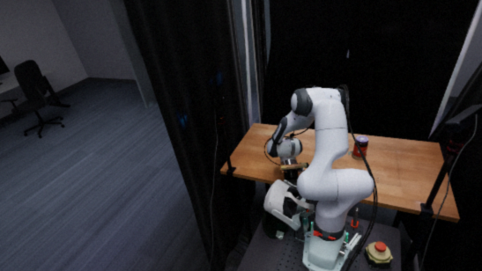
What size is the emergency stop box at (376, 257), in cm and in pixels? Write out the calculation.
True size ≈ 9.7 cm
Edge pixels: (366, 261), (390, 252)
Size in pixels = √((390 - 366)² + (261 - 252)²) = 26 px
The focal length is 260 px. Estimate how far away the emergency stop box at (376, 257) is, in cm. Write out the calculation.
Distance = focal length × true size / size in pixels = 260 × 9.7 / 26 = 97.0 cm
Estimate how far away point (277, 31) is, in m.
1.686
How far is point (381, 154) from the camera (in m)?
1.540
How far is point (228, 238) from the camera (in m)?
2.021
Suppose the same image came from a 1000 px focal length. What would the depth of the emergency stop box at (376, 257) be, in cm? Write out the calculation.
Distance = focal length × true size / size in pixels = 1000 × 9.7 / 26 = 373.1 cm
